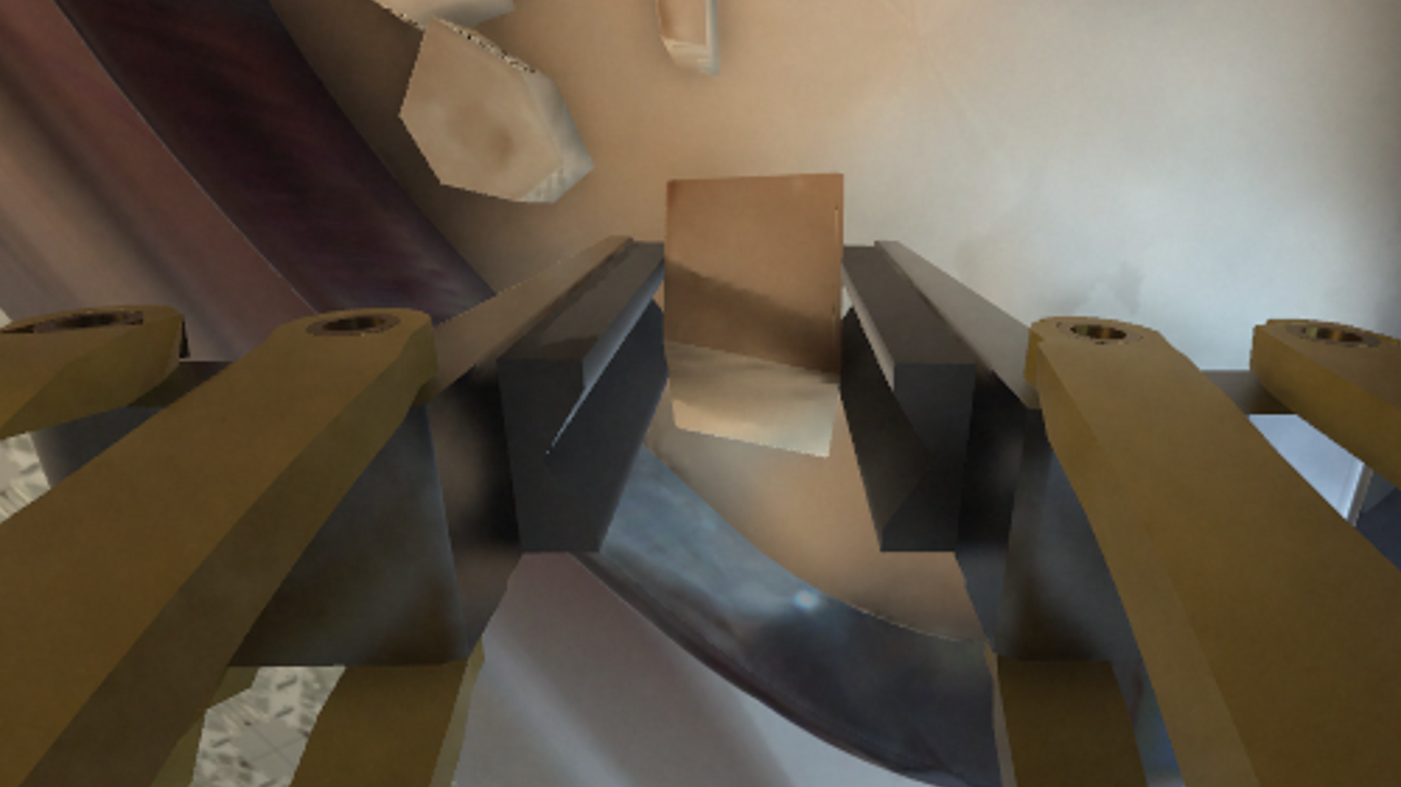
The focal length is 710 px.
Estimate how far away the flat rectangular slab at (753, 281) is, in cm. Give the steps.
True size ~ 4.6 cm
Endpoints: (753, 177), (753, 442)
Size in the image = 442 - 177 = 265 px
Distance from the camera = focal length * true size / size in the image = 710 * 4.6 / 265 = 12.3 cm
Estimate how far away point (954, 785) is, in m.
0.185
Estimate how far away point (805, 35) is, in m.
0.159
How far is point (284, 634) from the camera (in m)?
0.055
